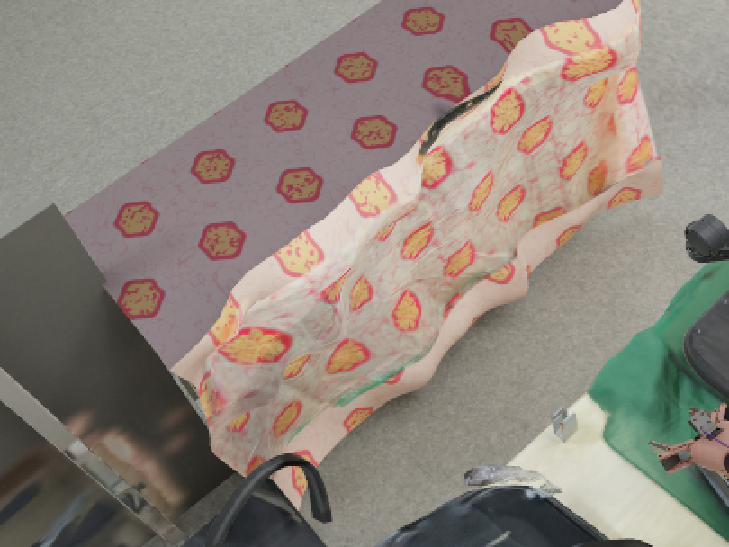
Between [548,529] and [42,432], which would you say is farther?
[42,432]

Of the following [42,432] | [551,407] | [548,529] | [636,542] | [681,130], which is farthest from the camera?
[681,130]

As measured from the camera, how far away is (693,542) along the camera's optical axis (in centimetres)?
176.0

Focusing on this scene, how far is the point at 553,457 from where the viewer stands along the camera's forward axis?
6.260 feet

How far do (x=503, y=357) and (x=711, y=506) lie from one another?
123.3 centimetres

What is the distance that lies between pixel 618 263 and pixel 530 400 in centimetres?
53.8

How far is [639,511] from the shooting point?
181.2 cm

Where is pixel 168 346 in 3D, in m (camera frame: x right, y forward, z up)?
(-0.401, 2.086, -0.149)

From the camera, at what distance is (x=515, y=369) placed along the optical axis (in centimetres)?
296.0

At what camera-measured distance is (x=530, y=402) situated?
288.8cm

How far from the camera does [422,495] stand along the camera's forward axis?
9.136ft

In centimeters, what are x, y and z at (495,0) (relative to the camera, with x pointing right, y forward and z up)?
(32.5, 252.5, 67.4)

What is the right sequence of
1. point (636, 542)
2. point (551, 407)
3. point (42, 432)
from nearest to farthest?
point (636, 542) → point (42, 432) → point (551, 407)

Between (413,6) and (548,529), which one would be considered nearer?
(548,529)

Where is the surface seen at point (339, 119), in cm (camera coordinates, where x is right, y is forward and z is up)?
(-5.9, 238.6, 36.0)

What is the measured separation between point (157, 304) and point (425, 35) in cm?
94.2

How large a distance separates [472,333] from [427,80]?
93.4 cm

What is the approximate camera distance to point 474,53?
2426mm

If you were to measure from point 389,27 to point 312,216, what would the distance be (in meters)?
0.612

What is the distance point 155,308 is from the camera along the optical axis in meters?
2.154

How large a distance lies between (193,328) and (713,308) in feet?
3.376

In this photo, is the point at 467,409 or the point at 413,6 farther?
the point at 467,409

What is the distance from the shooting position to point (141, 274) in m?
2.222
